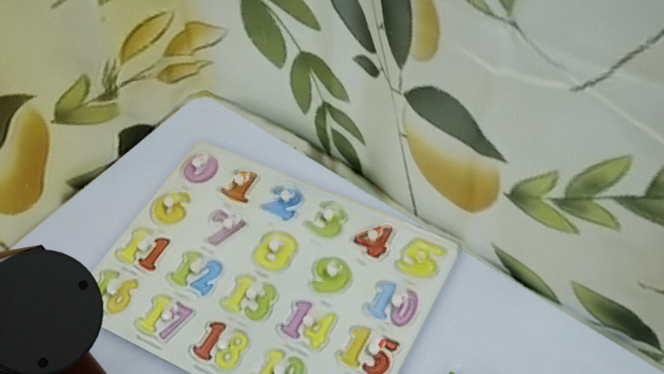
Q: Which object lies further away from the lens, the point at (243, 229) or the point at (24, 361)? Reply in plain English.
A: As for the point at (243, 229) and the point at (24, 361), the farther away is the point at (243, 229).
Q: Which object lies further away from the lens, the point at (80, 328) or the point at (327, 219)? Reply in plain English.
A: As for the point at (80, 328) and the point at (327, 219), the farther away is the point at (327, 219).
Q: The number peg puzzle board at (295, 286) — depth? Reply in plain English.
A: The distance between the camera and the number peg puzzle board at (295, 286) comes out to 0.692 m.
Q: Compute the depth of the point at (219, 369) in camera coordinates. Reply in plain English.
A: The range from the camera to the point at (219, 369) is 0.650 m.
